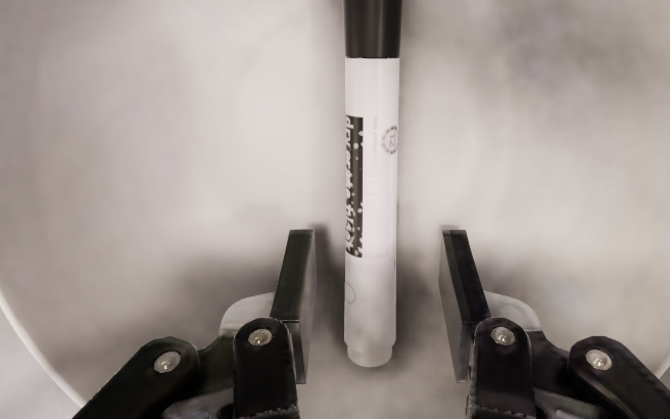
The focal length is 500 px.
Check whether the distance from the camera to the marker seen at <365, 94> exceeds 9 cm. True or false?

True

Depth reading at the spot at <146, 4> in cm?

13.6 cm

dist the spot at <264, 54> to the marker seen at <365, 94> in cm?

4.2 cm

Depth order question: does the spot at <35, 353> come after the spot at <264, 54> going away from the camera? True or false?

False

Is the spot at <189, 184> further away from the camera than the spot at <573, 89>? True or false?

True

